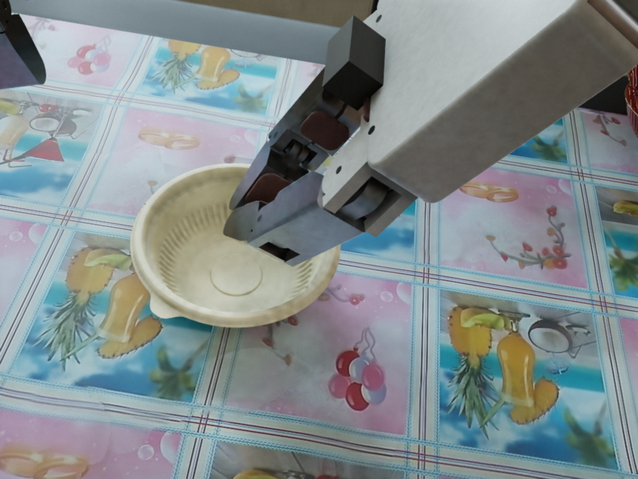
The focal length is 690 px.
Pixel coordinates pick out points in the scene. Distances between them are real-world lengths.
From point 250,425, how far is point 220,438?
0.069 feet

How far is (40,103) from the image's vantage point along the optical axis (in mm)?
629

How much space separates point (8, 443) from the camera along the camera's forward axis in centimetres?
43.1

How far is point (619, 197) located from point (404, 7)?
35.7cm

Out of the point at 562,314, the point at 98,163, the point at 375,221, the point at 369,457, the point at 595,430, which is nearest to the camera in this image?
the point at 375,221

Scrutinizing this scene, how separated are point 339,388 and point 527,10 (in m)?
0.292

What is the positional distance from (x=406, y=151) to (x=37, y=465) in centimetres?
30.1

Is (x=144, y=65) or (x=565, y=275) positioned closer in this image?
(x=565, y=275)

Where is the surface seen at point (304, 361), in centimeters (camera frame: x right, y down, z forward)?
(-1.0, 8.7, 49.1)

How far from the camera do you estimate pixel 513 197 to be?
2.036 feet

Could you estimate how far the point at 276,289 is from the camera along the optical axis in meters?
0.527

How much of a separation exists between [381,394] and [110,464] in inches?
7.25

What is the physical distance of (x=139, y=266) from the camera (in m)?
0.467

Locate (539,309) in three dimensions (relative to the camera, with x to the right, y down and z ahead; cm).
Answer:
(17.4, 5.5, 54.4)

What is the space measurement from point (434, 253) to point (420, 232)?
23 mm

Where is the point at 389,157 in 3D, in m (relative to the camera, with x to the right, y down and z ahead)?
(0.032, -0.038, 0.316)

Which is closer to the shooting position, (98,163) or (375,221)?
(375,221)

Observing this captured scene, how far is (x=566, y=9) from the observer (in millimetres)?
253

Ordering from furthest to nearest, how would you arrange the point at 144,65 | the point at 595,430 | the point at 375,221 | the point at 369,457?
the point at 144,65 → the point at 595,430 → the point at 369,457 → the point at 375,221

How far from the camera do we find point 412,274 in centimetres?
55.2

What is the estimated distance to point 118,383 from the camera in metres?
0.465

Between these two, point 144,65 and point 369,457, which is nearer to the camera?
point 369,457

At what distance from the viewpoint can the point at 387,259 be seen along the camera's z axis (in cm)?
55.9
